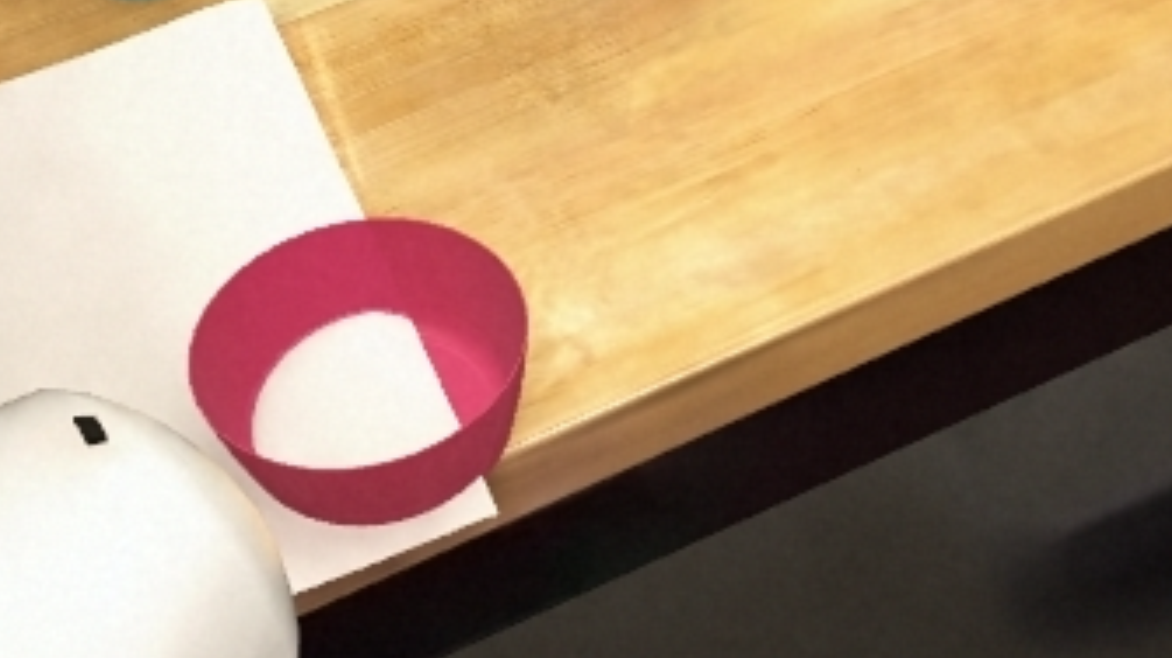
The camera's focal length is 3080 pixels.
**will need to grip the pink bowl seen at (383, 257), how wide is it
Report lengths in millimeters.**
About 122 mm

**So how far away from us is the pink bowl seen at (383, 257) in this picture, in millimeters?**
About 1126 mm

